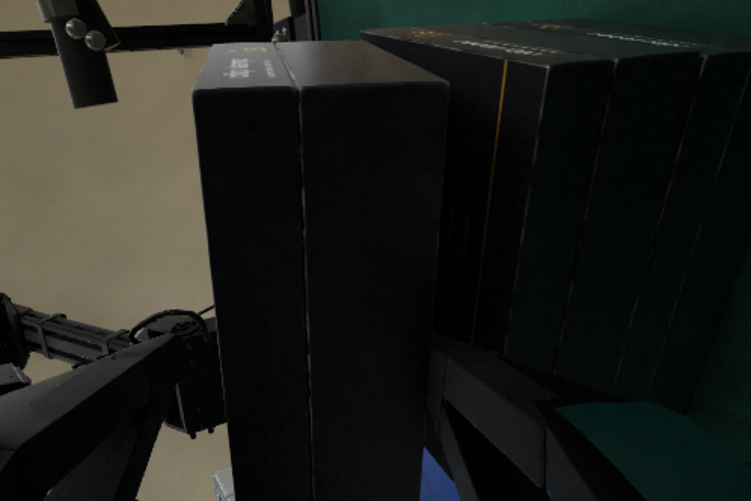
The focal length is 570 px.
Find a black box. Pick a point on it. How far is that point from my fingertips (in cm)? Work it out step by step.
Where the fingertips would meet: at (298, 340), depth ≈ 16.2 cm
Black box: at (349, 418), depth ≈ 14.6 cm
Ahead = object depth − fingertip depth = 14.6 − 16.2 = -1.6 cm
Right of the fingertips ≈ 1.4 cm
Down from the fingertips ≈ 1.7 cm
Straight-line distance = √(ahead² + right² + down²) = √((-1.6)² + 1.4² + 1.7²) = 2.7 cm
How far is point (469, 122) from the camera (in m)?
0.15
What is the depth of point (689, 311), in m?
0.19
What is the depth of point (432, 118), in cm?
11.7
